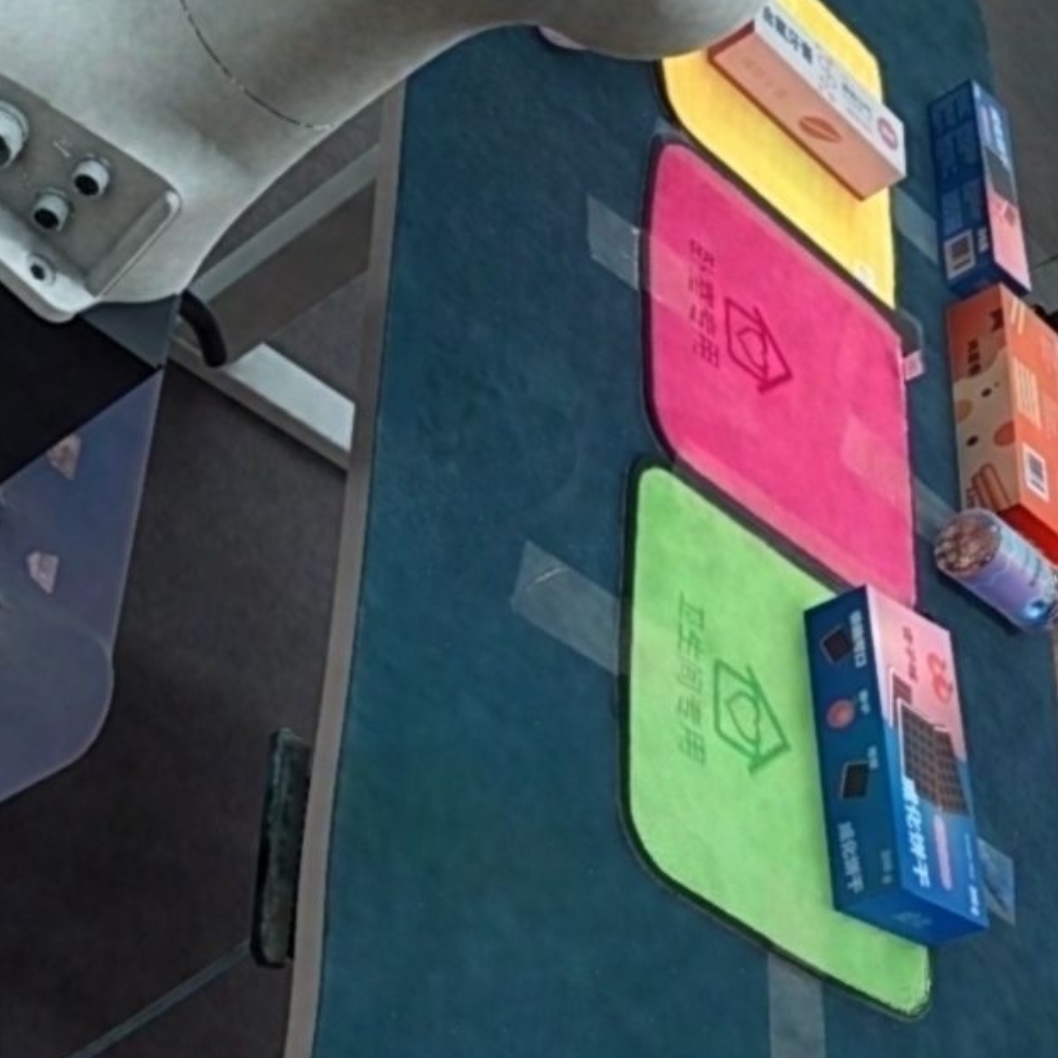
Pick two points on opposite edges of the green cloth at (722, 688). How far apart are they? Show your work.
True size ≈ 35.3 cm
Edges: (625, 495), (886, 1013)
Size in pixels = √((886 - 625)² + (1013 - 495)²) = 580 px
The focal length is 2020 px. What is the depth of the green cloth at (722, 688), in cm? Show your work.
Distance = focal length · true size / size in pixels = 2020 · 35.3 / 580 = 122.9 cm
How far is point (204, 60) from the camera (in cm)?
84.2
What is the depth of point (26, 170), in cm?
88.9
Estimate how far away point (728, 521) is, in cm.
128.8
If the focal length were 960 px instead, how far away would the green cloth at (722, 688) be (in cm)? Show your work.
Distance = focal length · true size / size in pixels = 960 · 35.3 / 580 = 58.4 cm
